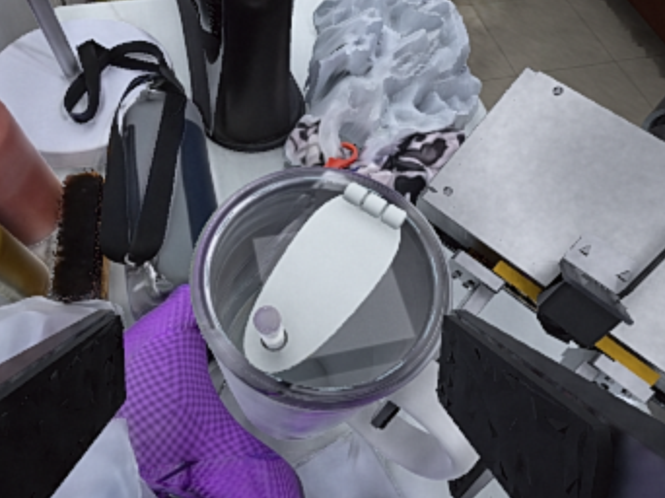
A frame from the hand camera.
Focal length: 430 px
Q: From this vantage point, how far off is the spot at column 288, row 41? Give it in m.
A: 0.421 metres from the camera.
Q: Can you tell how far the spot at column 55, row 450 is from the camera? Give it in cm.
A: Roughly 6.6 centimetres.
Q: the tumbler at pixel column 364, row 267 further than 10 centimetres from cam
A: yes
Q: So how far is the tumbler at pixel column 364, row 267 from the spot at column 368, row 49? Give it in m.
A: It comes to 0.382 metres.
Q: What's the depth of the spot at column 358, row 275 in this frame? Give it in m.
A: Roughly 0.167 metres from the viewpoint.
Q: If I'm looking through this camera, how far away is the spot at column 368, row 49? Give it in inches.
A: 18.9 inches.
